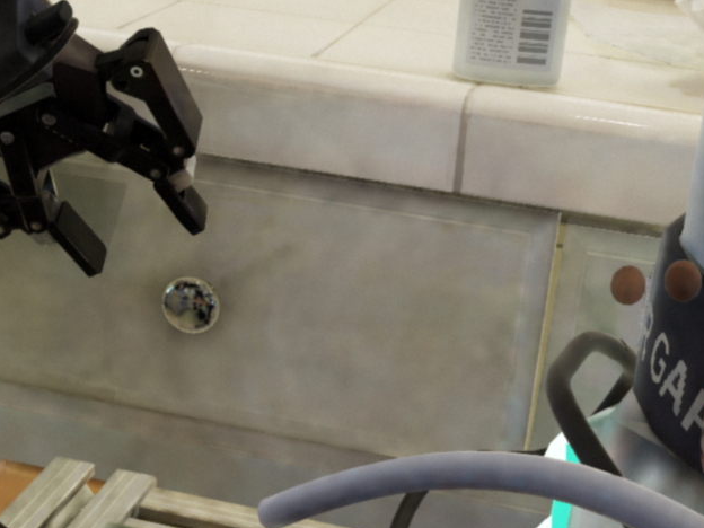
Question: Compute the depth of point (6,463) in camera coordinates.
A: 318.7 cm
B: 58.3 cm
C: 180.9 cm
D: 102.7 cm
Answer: B

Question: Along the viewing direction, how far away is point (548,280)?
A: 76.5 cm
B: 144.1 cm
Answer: A

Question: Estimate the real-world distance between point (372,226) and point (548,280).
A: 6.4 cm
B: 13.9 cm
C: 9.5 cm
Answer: C

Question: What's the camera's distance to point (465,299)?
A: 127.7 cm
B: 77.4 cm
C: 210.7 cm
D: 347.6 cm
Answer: B

